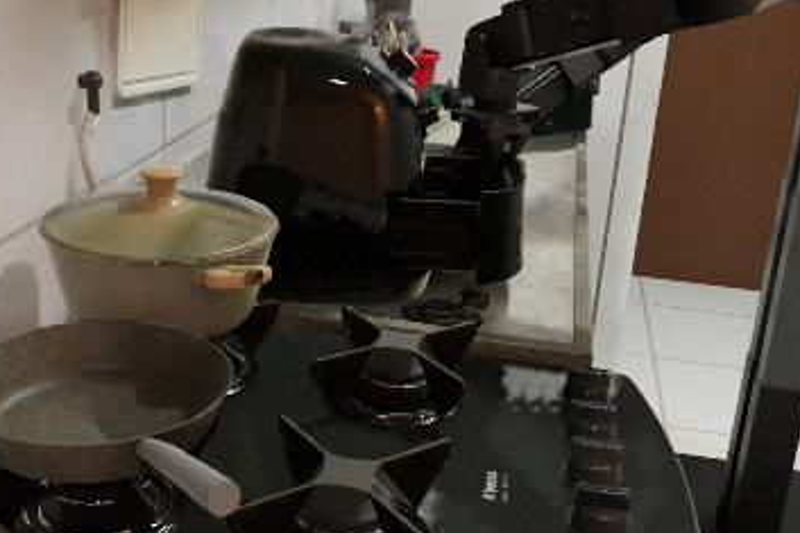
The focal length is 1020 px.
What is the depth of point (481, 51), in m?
1.253
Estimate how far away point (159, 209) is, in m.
0.924
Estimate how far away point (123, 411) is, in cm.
79.3
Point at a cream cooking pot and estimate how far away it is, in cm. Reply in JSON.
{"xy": [98, 289], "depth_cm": 87.8}
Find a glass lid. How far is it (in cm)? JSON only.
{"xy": [146, 218], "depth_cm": 90.6}
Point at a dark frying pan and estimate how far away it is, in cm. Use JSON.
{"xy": [164, 382], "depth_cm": 83.5}
